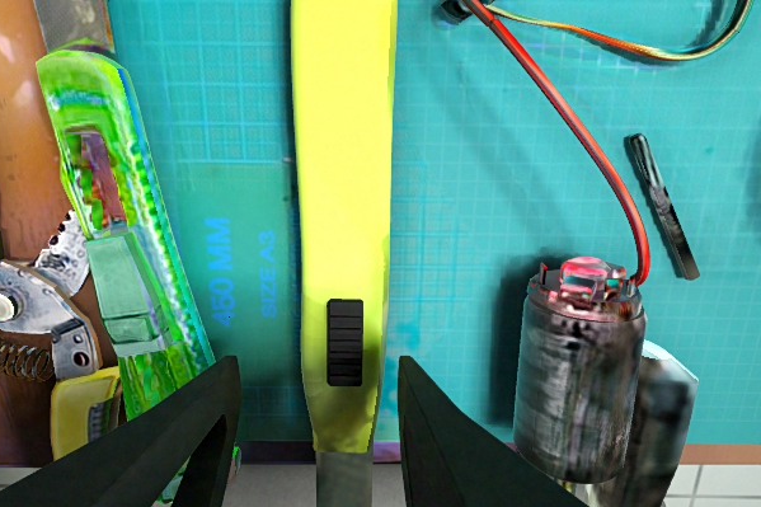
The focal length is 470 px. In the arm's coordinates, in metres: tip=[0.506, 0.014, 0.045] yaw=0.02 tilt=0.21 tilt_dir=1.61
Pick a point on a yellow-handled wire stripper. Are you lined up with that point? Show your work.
Yellow-handled wire stripper: pixel (24, 294)
Where the gripper would land: (322, 353)
Offset right in the picture: about -0.085 m
Offset up in the picture: about 0.016 m
Picture right, in the arm's axes = (cos(yaw), sin(yaw)) = (cos(0.02), sin(0.02)) = (1.000, 0.020)
Picture up, in the arm's axes = (-sin(yaw), cos(yaw)) = (-0.020, 1.000)
Move = offset right * picture right + offset up * picture up = -0.085 * (1.000, 0.020) + 0.016 * (-0.020, 1.000) = (-0.085, 0.014) m
Goal = tip + move = (0.506, 0.014) + (-0.085, 0.014) = (0.421, 0.028) m
Length of the move = sqrt((-0.085)^2 + 0.014^2) = 0.086 m
Lined up (within 0.02 m)? 0.086 >= 0.02, so no
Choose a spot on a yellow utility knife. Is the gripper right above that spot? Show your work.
Yellow utility knife: pixel (357, 209)
Where the gripper would land: (322, 353)
Offset right in the picture: about 0.010 m
Offset up in the picture: about 0.042 m
Picture right, in the arm's axes = (cos(yaw), sin(yaw)) = (cos(0.02), sin(0.02)) = (1.000, 0.020)
Picture up, in the arm's axes = (-sin(yaw), cos(yaw)) = (-0.020, 1.000)
Move = offset right * picture right + offset up * picture up = 0.010 * (1.000, 0.020) + 0.042 * (-0.020, 1.000) = (0.009, 0.042) m
Goal = tip + move = (0.506, 0.014) + (0.009, 0.042) = (0.515, 0.056) m
Length of the move = sqrt(0.009^2 + 0.042^2) = 0.043 m
Lined up (within 0.02 m)? 0.043 >= 0.02, so no
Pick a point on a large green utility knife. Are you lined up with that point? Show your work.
Large green utility knife: pixel (108, 137)
Where the gripper would land: (322, 353)
Offset right in the picture: about -0.051 m
Offset up in the picture: about 0.059 m
Picture right, in the arm's axes = (cos(yaw), sin(yaw)) = (cos(0.02), sin(0.02)) = (1.000, 0.020)
Picture up, in the arm's axes = (-sin(yaw), cos(yaw)) = (-0.020, 1.000)
Move = offset right * picture right + offset up * picture up = -0.051 * (1.000, 0.020) + 0.059 * (-0.020, 1.000) = (-0.052, 0.058) m
Goal = tip + move = (0.506, 0.014) + (-0.052, 0.058) = (0.454, 0.072) m
Length of the move = sqrt((-0.052)^2 + 0.058^2) = 0.078 m
Lined up (within 0.02 m)? 0.078 >= 0.02, so no
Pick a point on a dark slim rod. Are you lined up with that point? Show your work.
Dark slim rod: pixel (640, 145)
Where the gripper would land: (322, 353)
Offset right in the picture: about 0.085 m
Offset up in the picture: about 0.057 m
Picture right, in the arm's axes = (cos(yaw), sin(yaw)) = (cos(0.02), sin(0.02)) = (1.000, 0.020)
Picture up, in the arm's axes = (-sin(yaw), cos(yaw)) = (-0.020, 1.000)
Move = offset right * picture right + offset up * picture up = 0.085 * (1.000, 0.020) + 0.057 * (-0.020, 1.000) = (0.084, 0.059) m
Goal = tip + move = (0.506, 0.014) + (0.084, 0.059) = (0.590, 0.073) m
Length of the move = sqrt(0.084^2 + 0.059^2) = 0.103 m
Lined up (within 0.02 m)? 0.103 >= 0.02, so no
